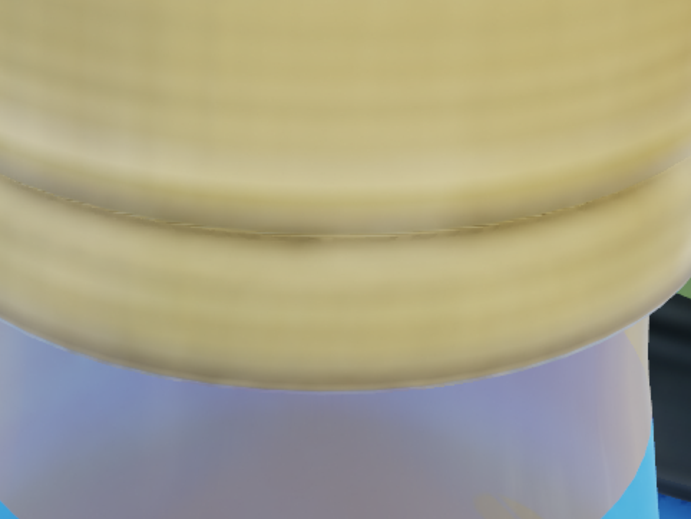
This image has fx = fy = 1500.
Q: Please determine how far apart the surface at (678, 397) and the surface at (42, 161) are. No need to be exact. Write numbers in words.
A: thirty-one centimetres
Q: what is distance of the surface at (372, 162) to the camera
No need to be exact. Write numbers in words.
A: four centimetres
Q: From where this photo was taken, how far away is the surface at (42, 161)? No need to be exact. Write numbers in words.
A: four centimetres
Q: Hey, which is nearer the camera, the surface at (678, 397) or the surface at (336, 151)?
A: the surface at (336, 151)
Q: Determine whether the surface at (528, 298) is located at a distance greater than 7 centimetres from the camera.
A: no
